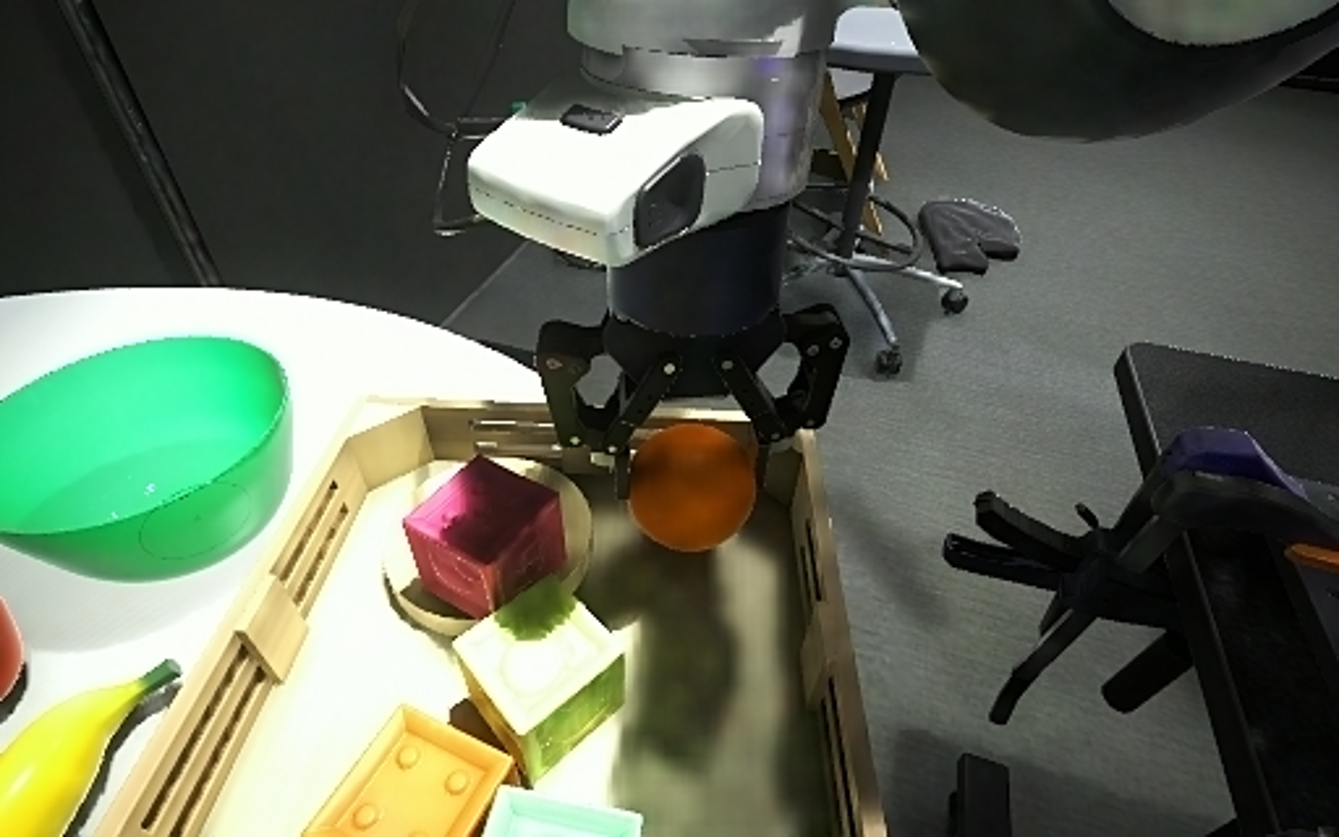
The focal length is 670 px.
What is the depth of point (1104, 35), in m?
0.11
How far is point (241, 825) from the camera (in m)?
0.28
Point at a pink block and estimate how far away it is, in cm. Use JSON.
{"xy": [519, 527], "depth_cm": 30.9}
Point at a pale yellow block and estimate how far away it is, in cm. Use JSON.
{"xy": [553, 702], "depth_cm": 26.7}
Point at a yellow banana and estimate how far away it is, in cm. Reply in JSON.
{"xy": [50, 804], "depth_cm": 25.8}
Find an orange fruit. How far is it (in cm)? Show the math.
Location: (710, 500)
Endpoints: (691, 423), (691, 551)
Apparent size = 551 − 423 = 128 px
True size ≈ 6.6 cm
Distance = focal length × true size / apparent size = 670 × 6.6 / 128 = 34.5 cm
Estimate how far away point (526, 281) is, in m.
2.00
